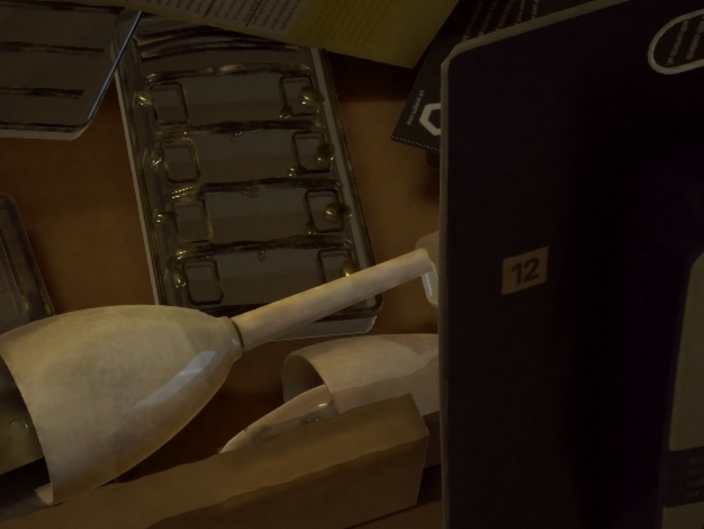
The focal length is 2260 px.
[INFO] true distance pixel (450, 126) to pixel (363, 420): 4.6 inches
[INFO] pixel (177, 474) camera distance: 15.2 inches
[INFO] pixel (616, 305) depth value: 12.8 inches
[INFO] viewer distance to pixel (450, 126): 11.3 inches
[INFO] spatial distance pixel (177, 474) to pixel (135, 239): 5.4 inches
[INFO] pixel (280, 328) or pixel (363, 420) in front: pixel (363, 420)
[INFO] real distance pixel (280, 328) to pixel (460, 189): 7.1 inches
